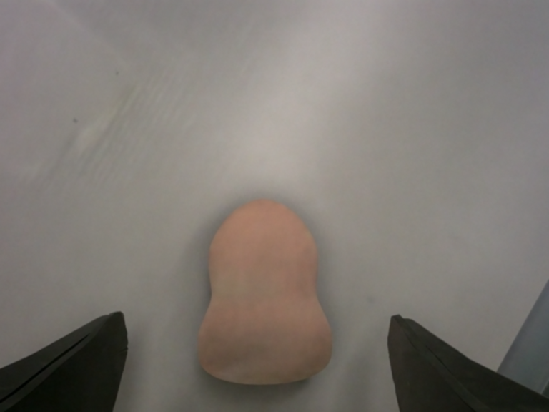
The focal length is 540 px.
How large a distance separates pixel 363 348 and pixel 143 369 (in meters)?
0.076

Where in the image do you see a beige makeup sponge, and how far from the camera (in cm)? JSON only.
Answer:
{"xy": [272, 242], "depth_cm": 15.1}

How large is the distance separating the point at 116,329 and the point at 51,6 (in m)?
0.118

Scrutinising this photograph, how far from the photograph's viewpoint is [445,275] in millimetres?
184

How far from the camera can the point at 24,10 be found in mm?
187

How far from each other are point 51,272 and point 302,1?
128 mm

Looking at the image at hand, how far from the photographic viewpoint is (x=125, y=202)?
0.185 metres

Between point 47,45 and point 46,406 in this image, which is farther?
point 47,45

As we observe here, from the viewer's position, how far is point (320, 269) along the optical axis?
7.25 inches

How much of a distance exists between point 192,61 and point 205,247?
0.064 meters

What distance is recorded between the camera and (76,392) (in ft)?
0.373

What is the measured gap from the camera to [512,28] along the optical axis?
18.5 cm

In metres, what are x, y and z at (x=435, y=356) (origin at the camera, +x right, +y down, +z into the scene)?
(0.034, 0.031, 0.112)

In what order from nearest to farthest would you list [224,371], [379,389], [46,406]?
[46,406]
[224,371]
[379,389]

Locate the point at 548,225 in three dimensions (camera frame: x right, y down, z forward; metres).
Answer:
(0.094, 0.007, 0.183)

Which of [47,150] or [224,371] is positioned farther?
[47,150]

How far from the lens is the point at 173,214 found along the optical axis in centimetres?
18.5

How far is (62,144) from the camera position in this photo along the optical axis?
18.6 cm
